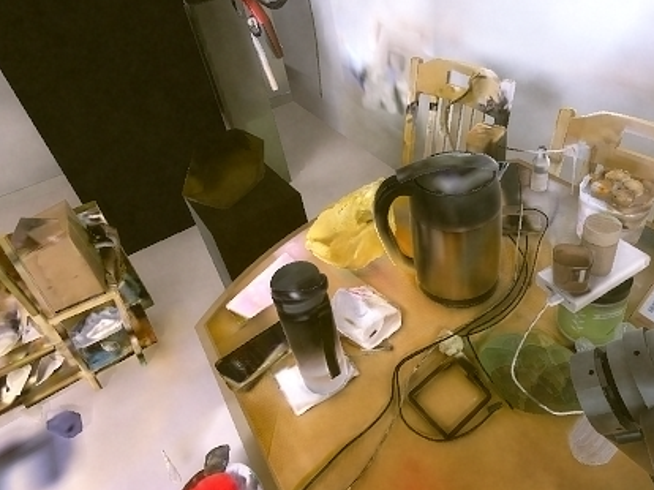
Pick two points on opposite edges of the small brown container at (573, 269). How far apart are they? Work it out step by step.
Real size ≈ 6.5 cm
Opposite edges: (573, 243), (573, 292)
Size in the image = 292 - 243 = 49 px
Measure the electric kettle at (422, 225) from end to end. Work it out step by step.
Real size ≈ 20.7 cm
Opposite edges: (374, 221), (502, 232)
Size in the image = √((502 - 374)² + (232 - 221)²) = 128 px
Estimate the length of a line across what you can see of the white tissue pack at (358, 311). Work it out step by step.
Real size ≈ 11.1 cm
Opposite edges: (334, 294), (389, 333)
Size in the image = √((389 - 334)² + (333 - 294)²) = 67 px
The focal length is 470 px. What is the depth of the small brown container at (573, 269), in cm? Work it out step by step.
Distance from the camera = focal length · real size / size in the image = 470 · 6.5 / 49 = 62.3 cm
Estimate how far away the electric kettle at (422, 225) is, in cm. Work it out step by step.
Distance from the camera = focal length · real size / size in the image = 470 · 20.7 / 128 = 76.0 cm
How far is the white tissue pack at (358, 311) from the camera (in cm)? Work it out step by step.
Distance from the camera = focal length · real size / size in the image = 470 · 11.1 / 67 = 77.9 cm
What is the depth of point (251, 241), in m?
1.477
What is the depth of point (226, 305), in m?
0.873
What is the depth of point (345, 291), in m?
0.768
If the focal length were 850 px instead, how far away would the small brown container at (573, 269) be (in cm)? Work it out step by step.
Distance from the camera = focal length · real size / size in the image = 850 · 6.5 / 49 = 112.8 cm
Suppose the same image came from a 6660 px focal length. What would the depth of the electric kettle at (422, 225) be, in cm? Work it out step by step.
Distance from the camera = focal length · real size / size in the image = 6660 · 20.7 / 128 = 1077.0 cm
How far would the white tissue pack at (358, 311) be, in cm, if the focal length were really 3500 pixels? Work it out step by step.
Distance from the camera = focal length · real size / size in the image = 3500 · 11.1 / 67 = 579.9 cm
